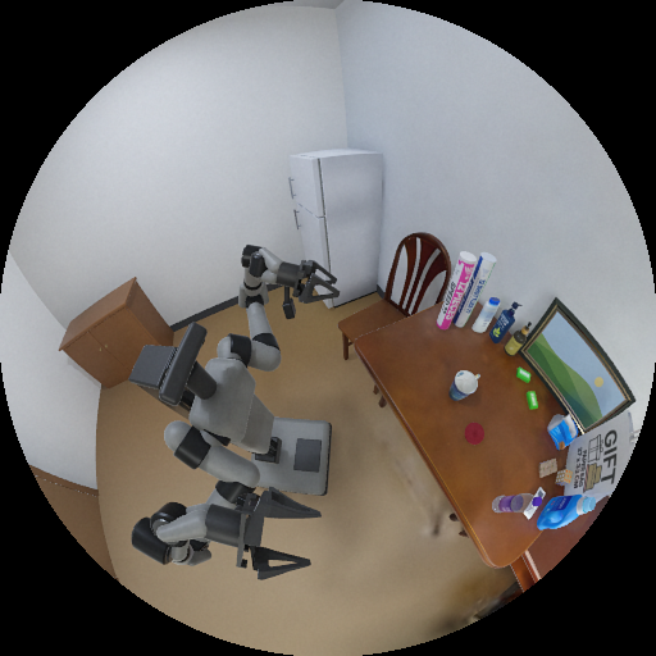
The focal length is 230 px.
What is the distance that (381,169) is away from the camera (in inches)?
52.61

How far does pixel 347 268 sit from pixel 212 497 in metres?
1.818

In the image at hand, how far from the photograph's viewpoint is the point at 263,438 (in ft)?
2.265

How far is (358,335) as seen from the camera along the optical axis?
4.646 feet

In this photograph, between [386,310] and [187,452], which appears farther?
[386,310]

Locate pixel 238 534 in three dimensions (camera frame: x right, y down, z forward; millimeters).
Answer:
(-108, 251, 178)

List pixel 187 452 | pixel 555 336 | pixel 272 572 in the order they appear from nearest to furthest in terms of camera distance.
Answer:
pixel 272 572 → pixel 187 452 → pixel 555 336

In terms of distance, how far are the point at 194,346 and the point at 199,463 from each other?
26.0 centimetres

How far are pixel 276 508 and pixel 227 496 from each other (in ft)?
1.020

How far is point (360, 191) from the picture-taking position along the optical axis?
1.417 meters

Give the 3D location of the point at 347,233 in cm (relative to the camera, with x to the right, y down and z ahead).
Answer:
(15.3, -72.5, 164.2)

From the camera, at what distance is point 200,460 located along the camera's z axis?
38.1 cm

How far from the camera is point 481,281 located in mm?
740

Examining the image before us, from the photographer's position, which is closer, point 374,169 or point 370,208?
point 374,169

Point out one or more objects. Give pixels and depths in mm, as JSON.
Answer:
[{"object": "white mug", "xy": [461, 386], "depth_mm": 752}, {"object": "dining chair", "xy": [356, 320], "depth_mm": 1492}, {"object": "clear water bottle", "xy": [514, 505], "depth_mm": 349}, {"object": "white pink shuttlecock tube", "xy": [463, 268], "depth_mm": 702}]

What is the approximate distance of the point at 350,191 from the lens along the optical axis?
4.558 feet

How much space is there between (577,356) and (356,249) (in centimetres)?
167.8

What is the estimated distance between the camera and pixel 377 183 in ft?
4.639
